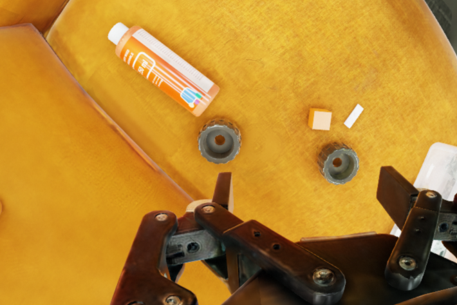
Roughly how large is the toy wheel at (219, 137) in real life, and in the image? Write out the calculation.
Actual size ≈ 6.2 cm
Edges: (219, 118), (219, 163)
Size in pixels = 163 - 118 = 45 px
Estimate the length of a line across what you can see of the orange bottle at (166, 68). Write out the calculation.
Actual size ≈ 4.8 cm
Edges: (154, 84), (177, 54)
Size in pixels = √((177 - 154)² + (84 - 54)²) = 38 px
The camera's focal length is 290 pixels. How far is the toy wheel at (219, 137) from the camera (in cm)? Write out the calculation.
Depth = focal length · actual size / size in pixels = 290 · 6.2 / 45 = 40.0 cm
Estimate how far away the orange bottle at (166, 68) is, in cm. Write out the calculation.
Depth = focal length · actual size / size in pixels = 290 · 4.8 / 38 = 36.6 cm
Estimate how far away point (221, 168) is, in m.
0.428
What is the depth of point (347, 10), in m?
0.368
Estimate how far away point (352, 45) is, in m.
0.382
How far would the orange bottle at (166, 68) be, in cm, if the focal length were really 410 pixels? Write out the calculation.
Depth = focal length · actual size / size in pixels = 410 · 4.8 / 38 = 51.8 cm
